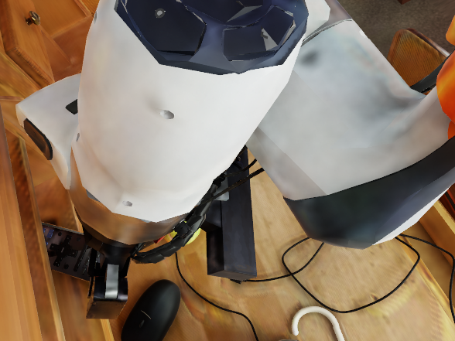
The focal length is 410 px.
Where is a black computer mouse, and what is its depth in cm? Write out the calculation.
Pixel: (141, 332)
Edge pixels: (133, 306), (169, 327)
Apparent size = √((169 − 133)² + (327 − 306)²) = 42 px
True size ≈ 6.1 cm
Distance from the camera = focal length × true size ÷ apparent size = 410 × 6.1 ÷ 42 = 59.5 cm
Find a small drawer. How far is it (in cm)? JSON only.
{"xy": [14, 28], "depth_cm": 54.7}
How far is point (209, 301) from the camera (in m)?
0.561
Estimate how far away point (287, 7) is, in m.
0.150
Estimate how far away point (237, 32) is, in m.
0.140
